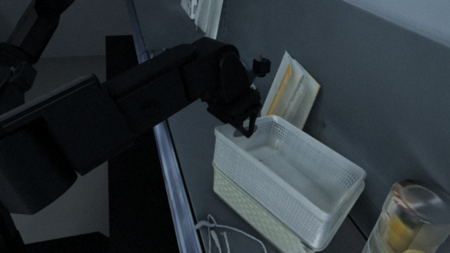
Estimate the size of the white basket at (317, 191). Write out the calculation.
Real size ≈ 24.8 cm
Edge pixels: (214, 130), (340, 209)
Size in the image = √((340 - 214)² + (209 - 130)²) = 149 px
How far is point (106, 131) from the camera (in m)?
0.408
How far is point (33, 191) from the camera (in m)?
0.360
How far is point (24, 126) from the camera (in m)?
0.372
